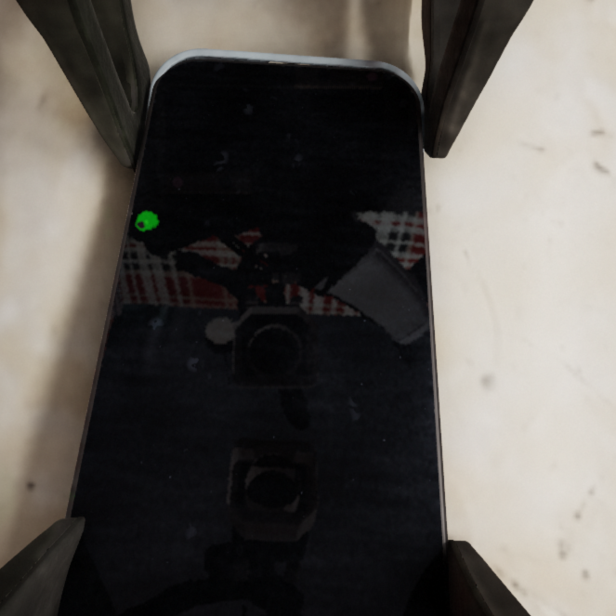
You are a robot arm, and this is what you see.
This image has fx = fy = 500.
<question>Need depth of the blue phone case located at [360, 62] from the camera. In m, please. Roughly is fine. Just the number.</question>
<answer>0.14</answer>
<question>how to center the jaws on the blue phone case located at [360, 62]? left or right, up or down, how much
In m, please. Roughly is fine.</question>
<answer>0.02 to the right / 0.08 up</answer>
